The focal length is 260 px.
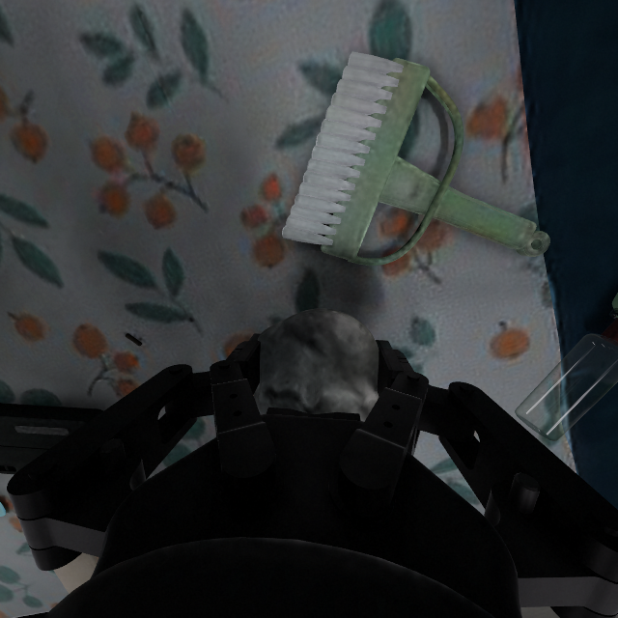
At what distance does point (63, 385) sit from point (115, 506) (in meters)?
0.22

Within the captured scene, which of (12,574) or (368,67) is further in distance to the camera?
(12,574)

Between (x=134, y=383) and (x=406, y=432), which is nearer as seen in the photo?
(x=406, y=432)

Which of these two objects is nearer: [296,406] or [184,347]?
[296,406]

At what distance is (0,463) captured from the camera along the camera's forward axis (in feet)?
0.74

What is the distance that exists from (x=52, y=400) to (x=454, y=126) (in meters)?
0.35

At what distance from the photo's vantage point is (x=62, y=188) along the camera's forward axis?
17.4 cm

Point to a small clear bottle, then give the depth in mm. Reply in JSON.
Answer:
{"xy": [539, 409], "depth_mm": 178}

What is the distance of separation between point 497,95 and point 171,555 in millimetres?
222

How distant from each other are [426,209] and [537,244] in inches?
2.91

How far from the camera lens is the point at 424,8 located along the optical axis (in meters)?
0.14

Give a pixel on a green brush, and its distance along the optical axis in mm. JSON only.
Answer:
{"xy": [374, 105], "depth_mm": 137}

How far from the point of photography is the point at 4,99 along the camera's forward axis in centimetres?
16.1

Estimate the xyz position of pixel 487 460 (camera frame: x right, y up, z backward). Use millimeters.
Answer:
(54, -46, -80)

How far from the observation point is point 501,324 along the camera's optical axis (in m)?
0.18

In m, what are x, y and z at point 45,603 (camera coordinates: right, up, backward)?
(-0.306, -0.343, -0.306)

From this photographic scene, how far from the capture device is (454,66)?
144mm

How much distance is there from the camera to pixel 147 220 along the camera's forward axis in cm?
17.7

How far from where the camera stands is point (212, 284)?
0.19 meters
